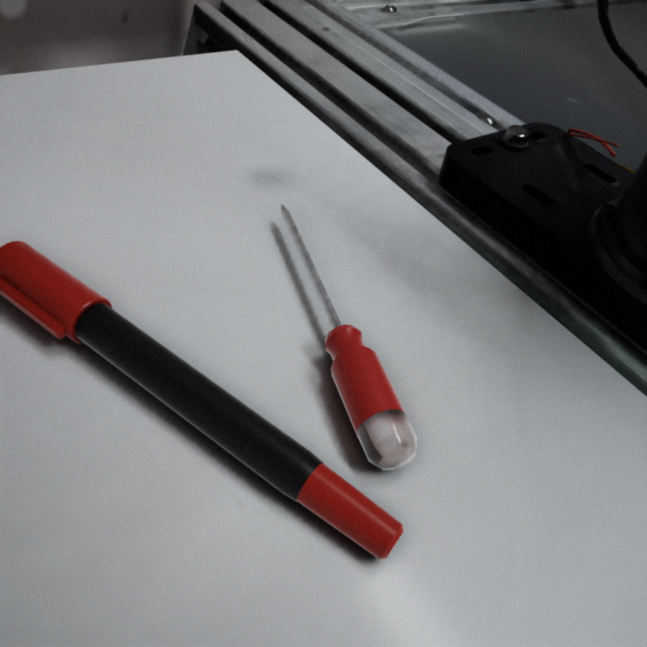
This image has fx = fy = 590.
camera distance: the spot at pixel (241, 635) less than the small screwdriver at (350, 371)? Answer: Yes
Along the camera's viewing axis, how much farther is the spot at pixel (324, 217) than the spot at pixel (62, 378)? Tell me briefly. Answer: Close to 2.7 inches.
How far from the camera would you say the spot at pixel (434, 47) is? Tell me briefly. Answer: Maybe 14.9 inches.
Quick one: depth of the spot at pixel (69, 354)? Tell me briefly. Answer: The spot at pixel (69, 354) sits about 6.5 inches away.
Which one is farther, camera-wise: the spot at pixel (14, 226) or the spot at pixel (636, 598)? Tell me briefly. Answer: That's the spot at pixel (14, 226).
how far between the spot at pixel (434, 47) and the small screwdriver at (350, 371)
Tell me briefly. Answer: approx 11.8 inches
